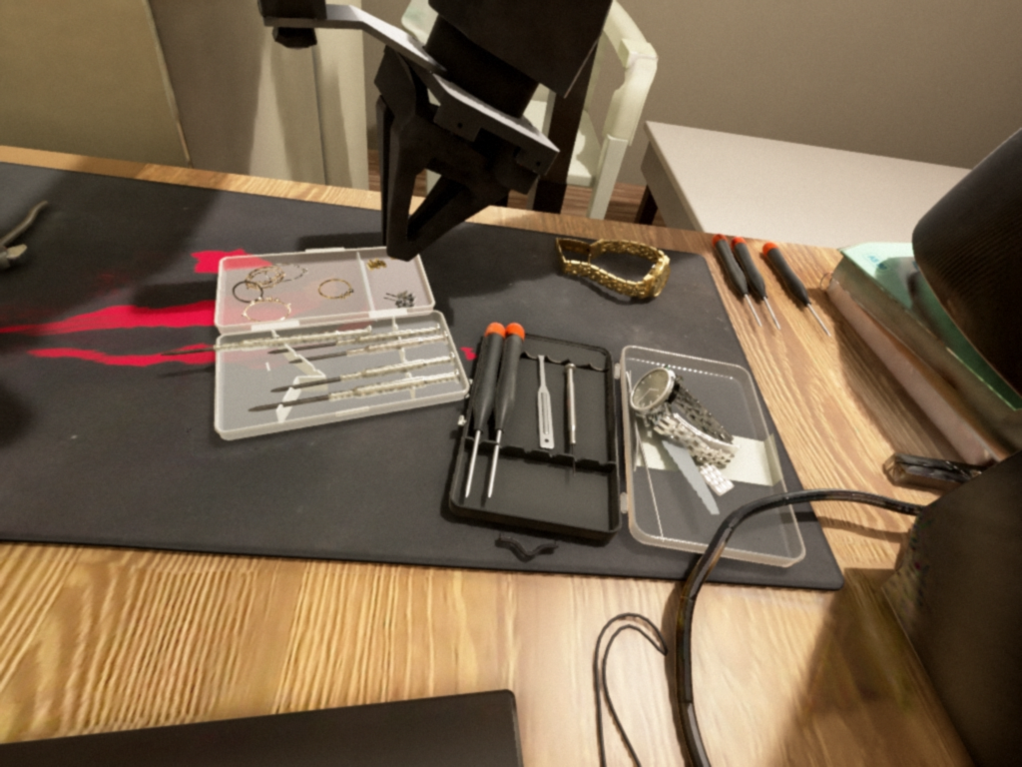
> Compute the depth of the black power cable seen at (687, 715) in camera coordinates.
That's 7.3 in.
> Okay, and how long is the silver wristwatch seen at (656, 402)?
It comes to about 2.3 in.
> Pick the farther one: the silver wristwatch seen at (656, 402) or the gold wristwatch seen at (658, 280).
Looks like the gold wristwatch.
